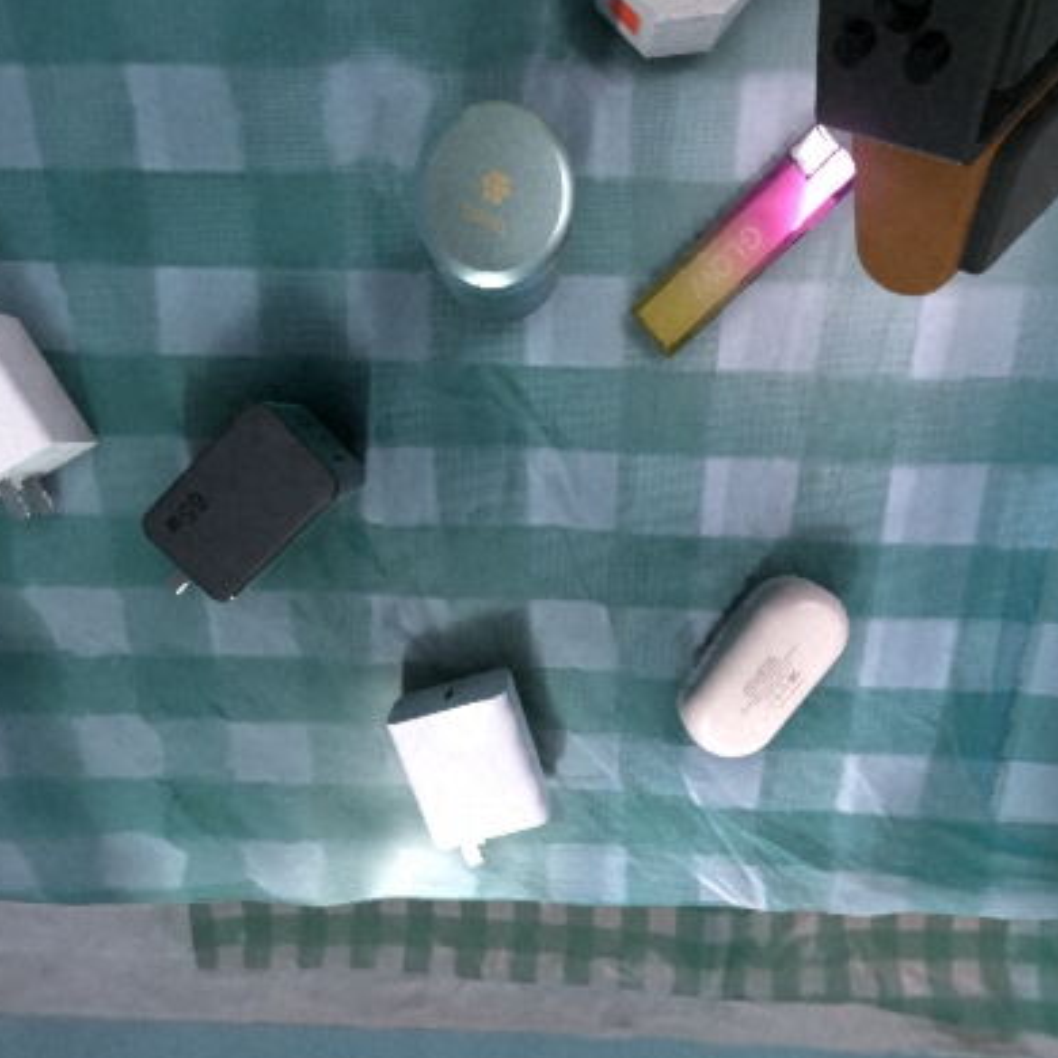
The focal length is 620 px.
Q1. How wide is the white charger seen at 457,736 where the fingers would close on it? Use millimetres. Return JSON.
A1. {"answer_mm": 51}

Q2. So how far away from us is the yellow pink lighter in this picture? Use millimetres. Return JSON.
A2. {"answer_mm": 217}

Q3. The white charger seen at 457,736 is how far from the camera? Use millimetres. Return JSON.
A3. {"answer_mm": 242}

